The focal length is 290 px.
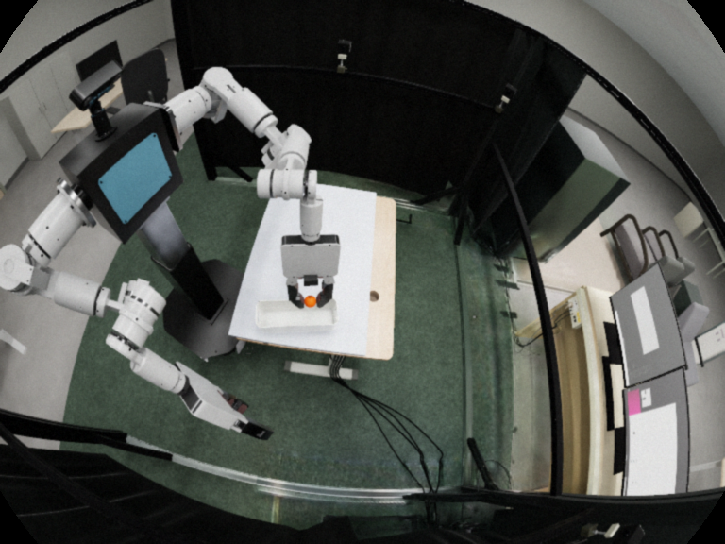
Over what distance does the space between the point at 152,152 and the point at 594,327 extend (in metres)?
1.96

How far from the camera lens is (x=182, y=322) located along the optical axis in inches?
52.77

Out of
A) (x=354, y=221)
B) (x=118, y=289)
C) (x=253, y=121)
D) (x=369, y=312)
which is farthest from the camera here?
(x=118, y=289)

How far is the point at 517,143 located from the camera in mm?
1675

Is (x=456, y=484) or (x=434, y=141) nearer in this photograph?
(x=456, y=484)

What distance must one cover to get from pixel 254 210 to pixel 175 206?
28.30 inches

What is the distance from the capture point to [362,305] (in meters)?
1.11

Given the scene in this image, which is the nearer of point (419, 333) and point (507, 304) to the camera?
point (419, 333)

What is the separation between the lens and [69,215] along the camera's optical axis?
0.44 m

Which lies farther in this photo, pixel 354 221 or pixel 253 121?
pixel 354 221

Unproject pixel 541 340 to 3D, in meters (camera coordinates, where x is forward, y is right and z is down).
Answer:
(1.922, 1.383, 0.529)

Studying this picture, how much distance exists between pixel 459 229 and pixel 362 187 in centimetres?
87.2

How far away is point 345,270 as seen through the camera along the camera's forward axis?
1171 mm

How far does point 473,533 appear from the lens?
1.12 meters

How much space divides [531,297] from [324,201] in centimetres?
182.7

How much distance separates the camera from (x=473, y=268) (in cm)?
214.6

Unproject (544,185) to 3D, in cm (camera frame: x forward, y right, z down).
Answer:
(164.7, 122.7, -58.3)

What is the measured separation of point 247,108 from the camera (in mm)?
747

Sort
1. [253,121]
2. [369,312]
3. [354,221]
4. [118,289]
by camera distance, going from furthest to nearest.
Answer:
[118,289]
[354,221]
[369,312]
[253,121]

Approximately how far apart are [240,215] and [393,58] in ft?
5.08

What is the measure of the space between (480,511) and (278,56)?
3111 millimetres

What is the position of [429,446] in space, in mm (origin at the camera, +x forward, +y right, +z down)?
(1461, 393, 1015)

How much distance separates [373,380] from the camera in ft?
5.33
